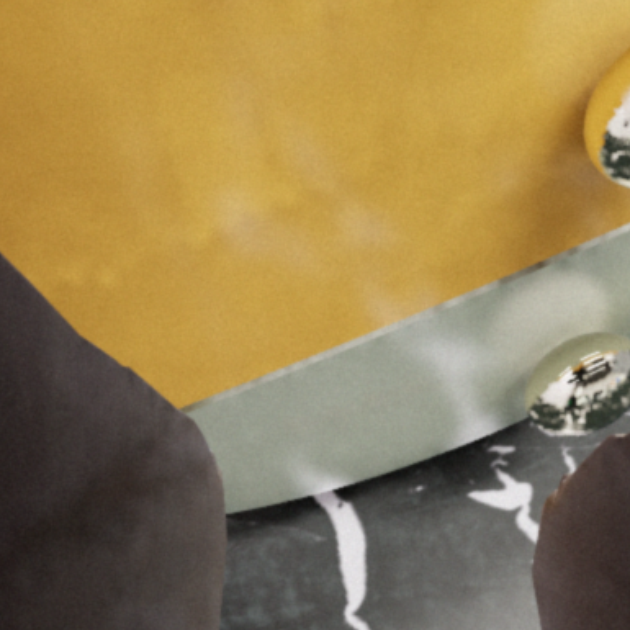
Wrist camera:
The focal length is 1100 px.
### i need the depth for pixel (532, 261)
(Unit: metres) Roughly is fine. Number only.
0.16

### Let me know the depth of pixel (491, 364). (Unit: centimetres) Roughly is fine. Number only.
19

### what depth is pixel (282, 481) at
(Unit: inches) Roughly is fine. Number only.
8

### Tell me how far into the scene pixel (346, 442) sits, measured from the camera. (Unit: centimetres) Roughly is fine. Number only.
19

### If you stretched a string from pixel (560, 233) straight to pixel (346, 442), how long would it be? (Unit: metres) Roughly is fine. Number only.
0.06

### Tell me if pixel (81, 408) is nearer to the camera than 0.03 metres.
No

